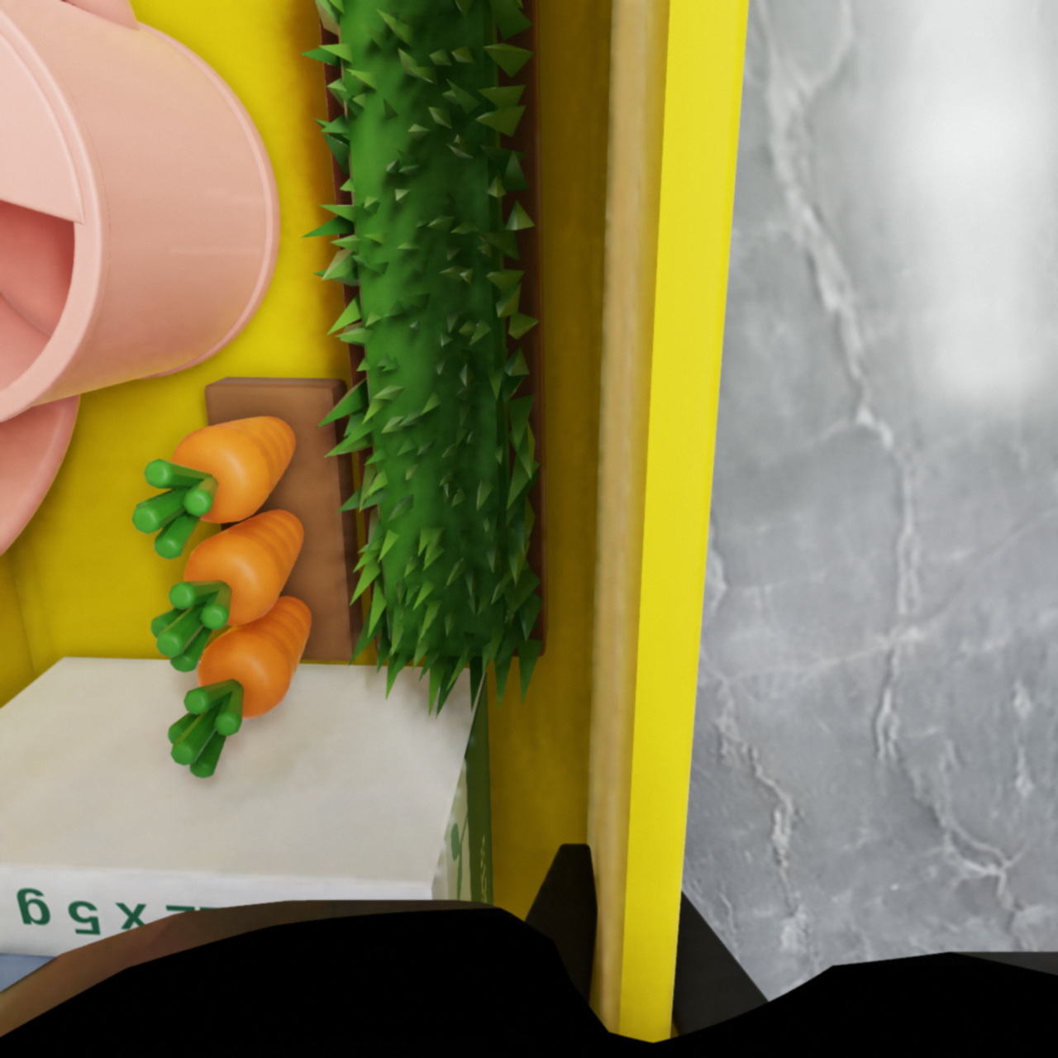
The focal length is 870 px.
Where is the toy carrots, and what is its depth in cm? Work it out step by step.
Pixel: (278, 500)
Edges: (234, 376), (257, 717)
Size in pixels = sqrt((257 - 234)^2 + (717 - 376)^2) = 342 px
Physical size ≈ 5.4 cm
Depth = focal length * physical size / size in pixels = 870 * 5.4 / 342 = 13.7 cm
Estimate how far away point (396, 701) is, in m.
0.15
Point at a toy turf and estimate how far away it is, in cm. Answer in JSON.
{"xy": [464, 283], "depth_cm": 11.9}
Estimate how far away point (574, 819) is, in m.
0.17
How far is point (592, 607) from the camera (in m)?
0.16
